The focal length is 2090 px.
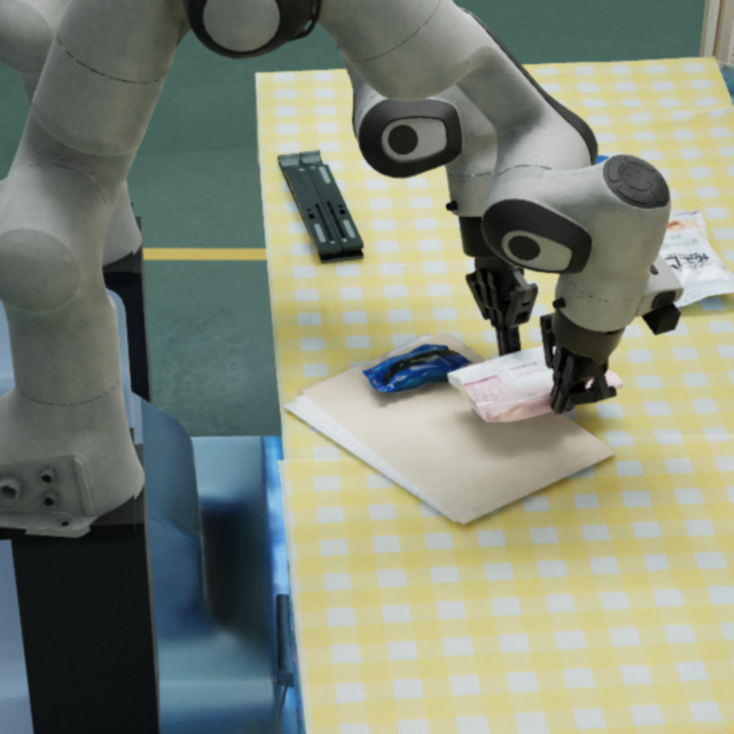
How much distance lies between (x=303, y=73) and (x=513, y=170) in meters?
1.053

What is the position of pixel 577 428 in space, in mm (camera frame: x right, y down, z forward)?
(234, 68, 2319)

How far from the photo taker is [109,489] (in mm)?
2181

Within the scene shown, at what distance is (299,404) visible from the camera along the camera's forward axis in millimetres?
2357

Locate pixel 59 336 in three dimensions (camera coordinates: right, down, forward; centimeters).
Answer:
(-30.4, -3.0, 205.9)

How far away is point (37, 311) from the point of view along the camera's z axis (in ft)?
6.510

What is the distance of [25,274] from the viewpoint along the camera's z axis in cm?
194.1

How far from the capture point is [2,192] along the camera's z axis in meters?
2.012

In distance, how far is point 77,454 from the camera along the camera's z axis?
2.136 meters

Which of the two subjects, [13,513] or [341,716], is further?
[13,513]

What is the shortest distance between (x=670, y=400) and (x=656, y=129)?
2.161ft

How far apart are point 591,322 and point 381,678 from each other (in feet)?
1.375

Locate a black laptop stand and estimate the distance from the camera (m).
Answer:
(329, 233), 2.650 m

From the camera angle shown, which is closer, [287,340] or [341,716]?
[341,716]

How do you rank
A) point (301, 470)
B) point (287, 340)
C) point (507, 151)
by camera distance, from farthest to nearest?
point (287, 340) → point (301, 470) → point (507, 151)

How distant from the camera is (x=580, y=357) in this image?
2.184 metres

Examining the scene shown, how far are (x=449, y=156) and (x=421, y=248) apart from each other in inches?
16.12

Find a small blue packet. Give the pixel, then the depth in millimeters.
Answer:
[393,375], 2360 millimeters

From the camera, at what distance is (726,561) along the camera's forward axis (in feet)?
7.027
